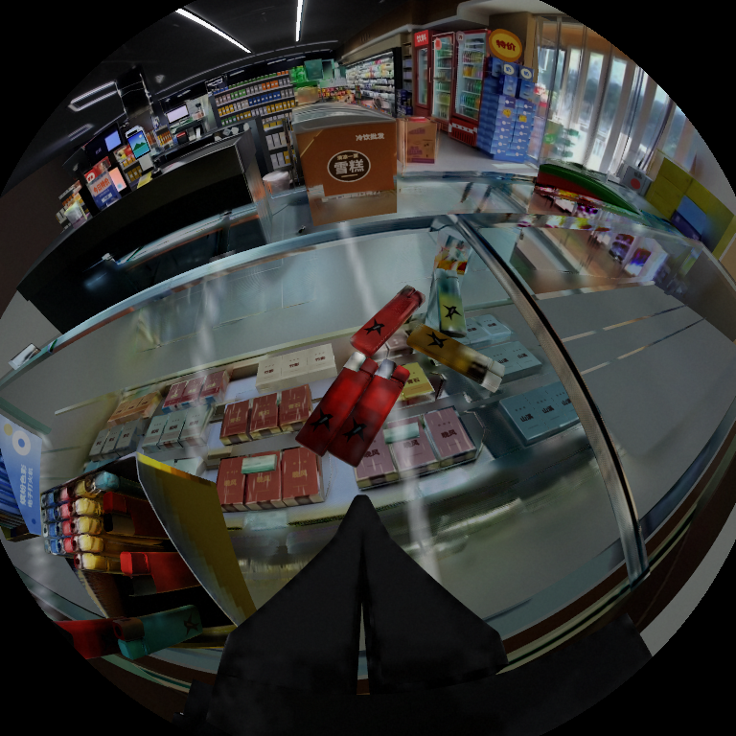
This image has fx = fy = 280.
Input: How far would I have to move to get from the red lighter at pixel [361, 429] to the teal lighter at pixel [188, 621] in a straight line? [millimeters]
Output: 183 millimeters.
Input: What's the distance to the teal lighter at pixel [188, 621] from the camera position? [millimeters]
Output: 98 millimeters.
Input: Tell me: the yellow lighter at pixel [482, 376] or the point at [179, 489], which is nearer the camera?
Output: The point at [179, 489].
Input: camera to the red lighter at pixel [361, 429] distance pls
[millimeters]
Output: 181 millimeters.
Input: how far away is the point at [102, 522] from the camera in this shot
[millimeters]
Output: 92 millimeters.
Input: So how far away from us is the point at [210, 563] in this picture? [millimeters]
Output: 116 millimeters.
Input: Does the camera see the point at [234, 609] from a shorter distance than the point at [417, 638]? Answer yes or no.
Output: No.
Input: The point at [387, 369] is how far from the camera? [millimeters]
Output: 204 millimeters.
